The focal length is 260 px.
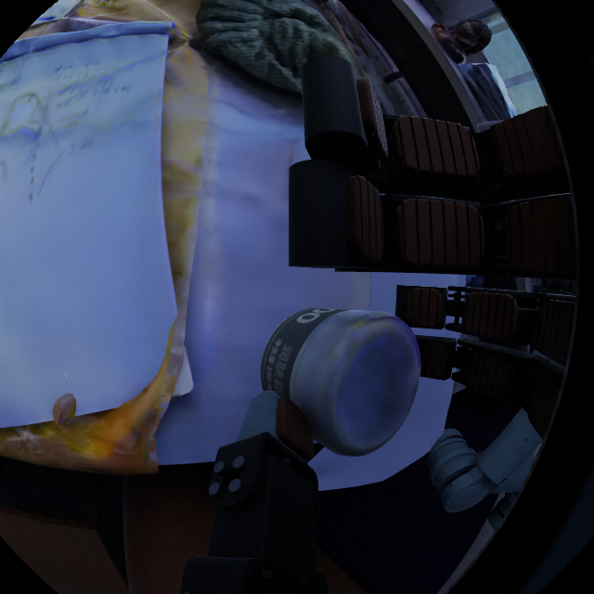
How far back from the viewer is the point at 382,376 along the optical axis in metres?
0.10

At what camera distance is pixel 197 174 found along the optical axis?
6.24 inches

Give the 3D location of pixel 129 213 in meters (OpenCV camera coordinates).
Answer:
(-0.101, -0.051, 0.131)

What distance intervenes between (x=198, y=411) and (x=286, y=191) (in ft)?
0.58

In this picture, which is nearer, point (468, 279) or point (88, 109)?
point (88, 109)

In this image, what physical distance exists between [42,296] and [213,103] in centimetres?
18.5

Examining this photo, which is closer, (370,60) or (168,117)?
(168,117)

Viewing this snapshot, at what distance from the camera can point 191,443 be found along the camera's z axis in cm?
15.9

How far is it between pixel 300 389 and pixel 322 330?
0.078 feet

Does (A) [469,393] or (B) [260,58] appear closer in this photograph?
(B) [260,58]

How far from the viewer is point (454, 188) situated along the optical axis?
6.2 cm

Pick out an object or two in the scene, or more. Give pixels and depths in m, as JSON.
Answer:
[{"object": "short white cylindrical container", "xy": [271, 365], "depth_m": 0.113}]

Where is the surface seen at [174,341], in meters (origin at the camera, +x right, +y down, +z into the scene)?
(-0.073, 0.026, 0.142)

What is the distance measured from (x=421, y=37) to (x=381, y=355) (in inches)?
16.99

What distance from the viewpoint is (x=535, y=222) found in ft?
0.14

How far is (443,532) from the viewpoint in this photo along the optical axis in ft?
1.46

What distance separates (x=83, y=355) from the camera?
11.7 cm

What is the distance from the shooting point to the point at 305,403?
88 mm
